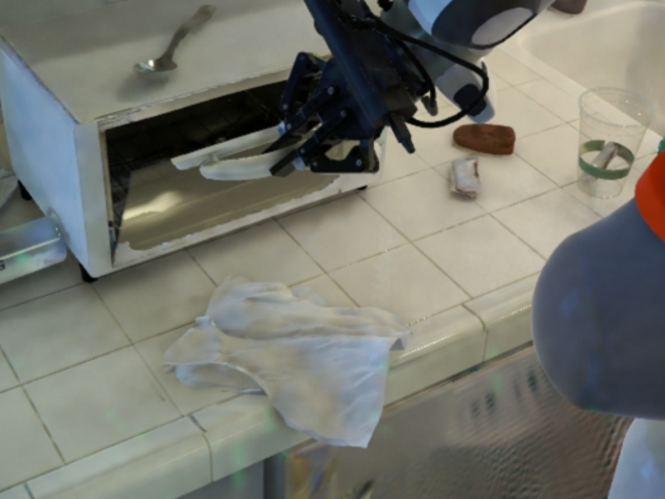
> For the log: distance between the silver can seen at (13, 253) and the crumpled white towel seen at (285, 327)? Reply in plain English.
The vector from the silver can seen at (13, 253) to the crumpled white towel seen at (285, 327) has a length of 29 cm.
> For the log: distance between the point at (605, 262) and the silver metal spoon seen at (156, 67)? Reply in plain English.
The vector from the point at (605, 262) to the silver metal spoon seen at (156, 67) has a length of 65 cm.
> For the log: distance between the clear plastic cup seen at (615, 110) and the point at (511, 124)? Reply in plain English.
The vector from the clear plastic cup seen at (615, 110) to the point at (511, 124) has a length of 17 cm.
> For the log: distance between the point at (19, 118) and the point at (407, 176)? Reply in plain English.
The vector from the point at (19, 118) to the point at (407, 176) has a length of 45 cm.
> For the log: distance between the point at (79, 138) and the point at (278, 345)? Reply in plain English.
The vector from the point at (79, 138) to the point at (278, 345) has a length of 27 cm.
